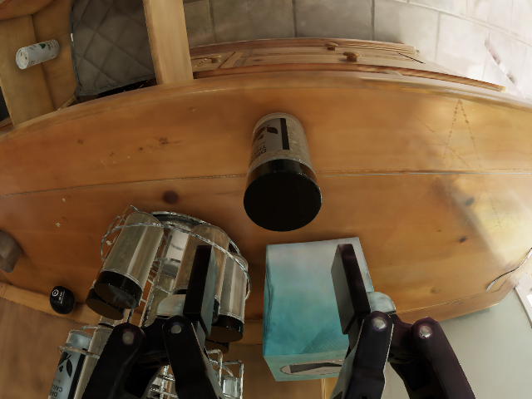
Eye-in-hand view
How big is the sideways gap from the hand to the wire spice rack located at (177, 224), and which way in millimetres? Left 96mm
Find the left/right offset of the spot at pixel (474, 195) relative to the tips of the gripper. Give it in millimetres. Right 246mm
how far do the fingers have to go forward to get to the wire spice rack located at (177, 224)
Give it in millimetres. 106mm
The spot at pixel (169, 187) or the spot at pixel (321, 382) — which is the hand nearer to? The spot at pixel (169, 187)
how far ahead along the gripper direction is the spot at pixel (474, 195)
Give it in millimetres. 116mm
